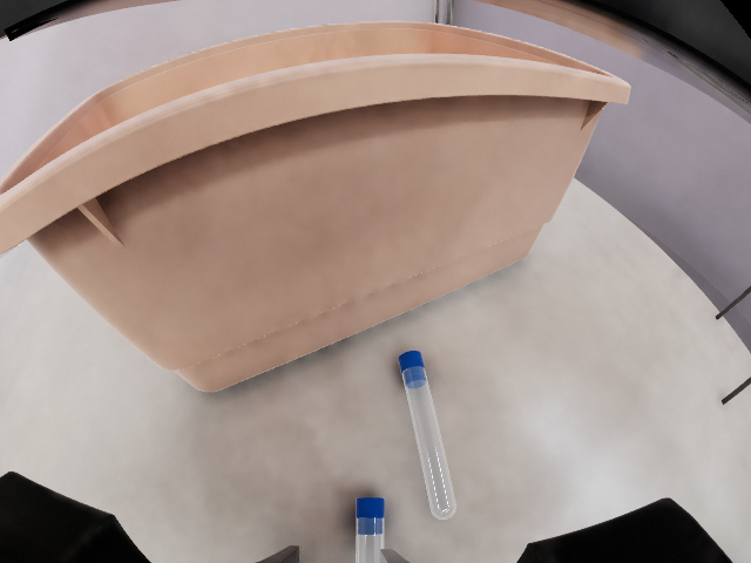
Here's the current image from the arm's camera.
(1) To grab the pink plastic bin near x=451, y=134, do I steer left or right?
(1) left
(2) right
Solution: 2
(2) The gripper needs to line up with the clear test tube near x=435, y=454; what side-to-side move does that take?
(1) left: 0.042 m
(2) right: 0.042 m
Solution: 2
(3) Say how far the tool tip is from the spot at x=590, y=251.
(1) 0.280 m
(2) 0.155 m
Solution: 1
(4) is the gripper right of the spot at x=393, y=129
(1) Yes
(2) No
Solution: 2
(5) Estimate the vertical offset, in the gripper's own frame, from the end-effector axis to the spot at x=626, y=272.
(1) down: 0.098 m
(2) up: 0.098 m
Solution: 2
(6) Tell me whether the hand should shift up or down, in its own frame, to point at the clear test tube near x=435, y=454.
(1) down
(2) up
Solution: 2
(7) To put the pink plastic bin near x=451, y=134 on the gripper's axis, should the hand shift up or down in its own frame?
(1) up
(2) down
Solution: 1
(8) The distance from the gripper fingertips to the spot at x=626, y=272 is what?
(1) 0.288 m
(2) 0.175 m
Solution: 1
